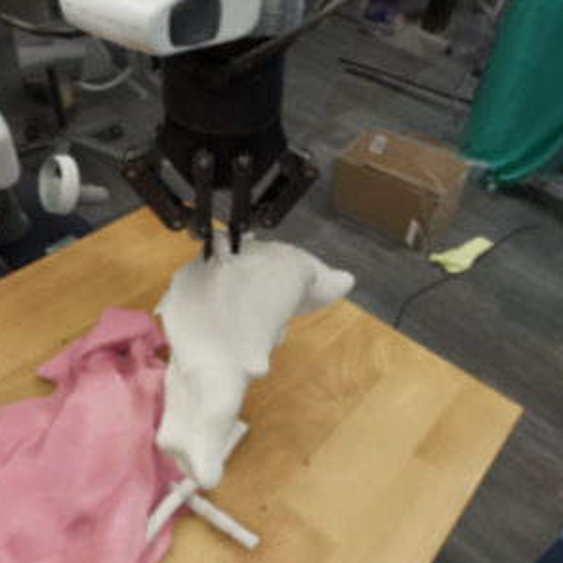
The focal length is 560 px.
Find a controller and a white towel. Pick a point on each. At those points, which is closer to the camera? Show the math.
Controller: pixel (58, 201), depth ≈ 85.1 cm
White towel: pixel (245, 296), depth ≈ 41.1 cm
Depths: 41.1 < 85.1
Closer: white towel
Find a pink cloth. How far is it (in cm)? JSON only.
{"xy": [88, 470], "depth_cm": 50.5}
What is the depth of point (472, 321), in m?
2.043
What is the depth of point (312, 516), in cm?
53.1
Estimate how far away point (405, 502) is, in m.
0.551
